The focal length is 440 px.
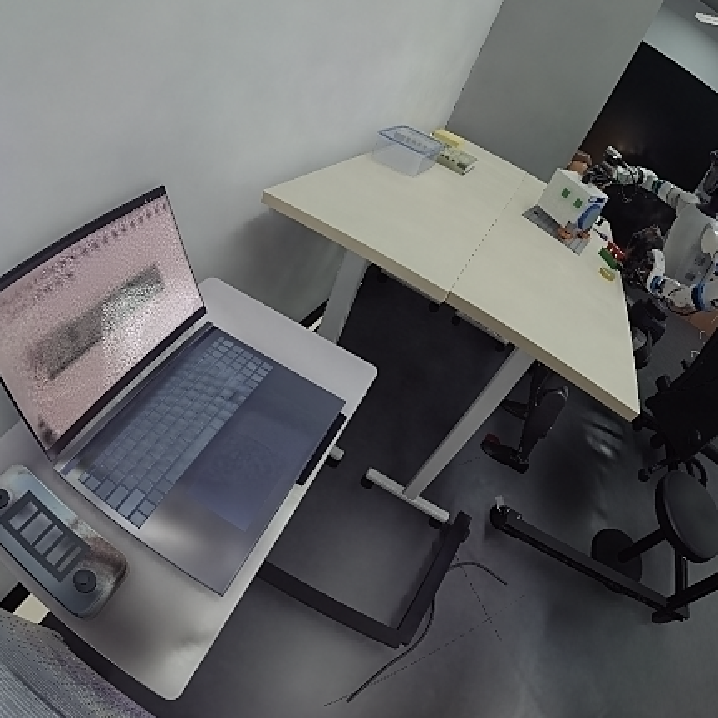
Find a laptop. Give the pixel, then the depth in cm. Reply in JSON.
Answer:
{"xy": [191, 442], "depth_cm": 56.6}

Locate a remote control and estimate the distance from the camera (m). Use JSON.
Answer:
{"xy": [50, 529], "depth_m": 0.405}

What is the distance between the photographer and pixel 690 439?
1.458 meters

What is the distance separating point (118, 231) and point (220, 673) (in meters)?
0.942

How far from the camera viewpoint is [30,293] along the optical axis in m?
0.420

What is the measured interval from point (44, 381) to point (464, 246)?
2.525ft

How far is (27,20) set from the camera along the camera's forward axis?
0.840 ft

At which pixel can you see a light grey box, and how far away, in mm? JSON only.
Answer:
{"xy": [577, 196], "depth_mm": 1038}

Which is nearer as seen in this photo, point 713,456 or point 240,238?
point 240,238

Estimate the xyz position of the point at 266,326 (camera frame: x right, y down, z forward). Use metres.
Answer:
(-0.168, -0.059, 0.790)

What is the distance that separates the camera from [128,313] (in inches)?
22.34

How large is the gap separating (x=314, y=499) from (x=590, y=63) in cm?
201.7

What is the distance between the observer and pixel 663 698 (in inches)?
37.57

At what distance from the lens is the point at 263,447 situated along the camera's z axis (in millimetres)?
598

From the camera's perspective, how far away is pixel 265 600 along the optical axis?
97.0 cm

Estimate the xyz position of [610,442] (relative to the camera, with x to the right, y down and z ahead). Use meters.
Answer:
(1.169, 0.391, 1.798)

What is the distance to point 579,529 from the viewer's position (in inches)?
55.27

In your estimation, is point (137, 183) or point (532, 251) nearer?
point (137, 183)

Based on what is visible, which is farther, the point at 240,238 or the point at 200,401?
the point at 240,238

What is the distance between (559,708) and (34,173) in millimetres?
1655

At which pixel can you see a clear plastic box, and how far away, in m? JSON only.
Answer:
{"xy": [416, 140], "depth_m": 1.075}
